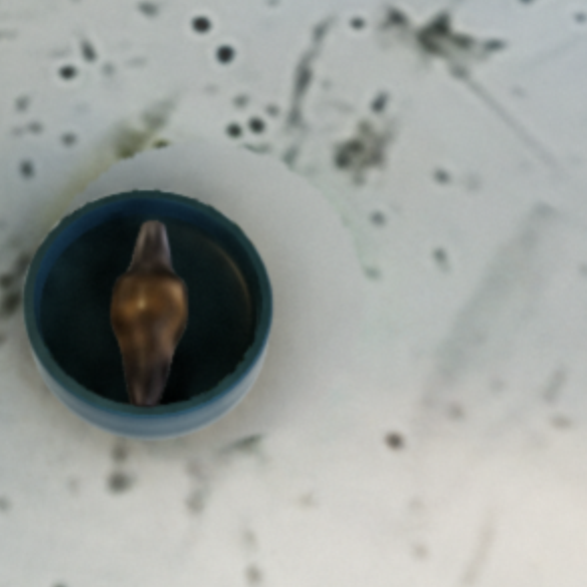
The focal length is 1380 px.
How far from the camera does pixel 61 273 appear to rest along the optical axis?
0.175 metres

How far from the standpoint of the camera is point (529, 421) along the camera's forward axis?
18.1cm

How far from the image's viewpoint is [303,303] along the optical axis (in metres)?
0.184

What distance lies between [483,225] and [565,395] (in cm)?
2.5

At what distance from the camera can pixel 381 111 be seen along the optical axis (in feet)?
0.639

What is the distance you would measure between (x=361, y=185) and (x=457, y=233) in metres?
0.015

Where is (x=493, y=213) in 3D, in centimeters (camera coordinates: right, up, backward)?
(2.7, 1.1, -19.1)

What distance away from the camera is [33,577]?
0.552 ft

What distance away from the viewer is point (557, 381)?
0.183 metres

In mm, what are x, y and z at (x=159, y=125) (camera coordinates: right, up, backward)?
(-19, 23, -191)

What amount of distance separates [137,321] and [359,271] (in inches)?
1.40

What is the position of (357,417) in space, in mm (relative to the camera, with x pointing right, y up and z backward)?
(8, -16, -179)

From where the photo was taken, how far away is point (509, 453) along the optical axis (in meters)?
0.179

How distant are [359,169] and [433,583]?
0.056 metres

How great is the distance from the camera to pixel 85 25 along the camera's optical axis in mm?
196

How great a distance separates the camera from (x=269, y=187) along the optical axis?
0.189 meters
